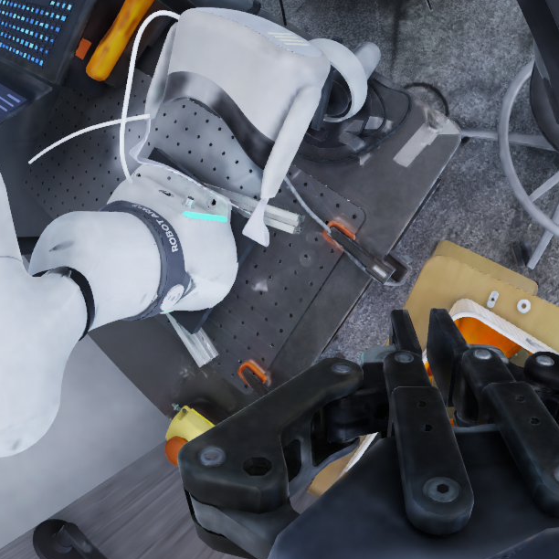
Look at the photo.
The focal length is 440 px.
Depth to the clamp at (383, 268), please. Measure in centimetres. 49.4 centimetres
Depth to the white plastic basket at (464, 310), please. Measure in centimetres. 44.9 centimetres
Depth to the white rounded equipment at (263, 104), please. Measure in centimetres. 36.1 centimetres
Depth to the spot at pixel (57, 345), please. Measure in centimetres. 29.5 centimetres
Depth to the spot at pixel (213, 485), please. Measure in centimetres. 8.1 centimetres
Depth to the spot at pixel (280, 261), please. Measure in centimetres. 57.9 centimetres
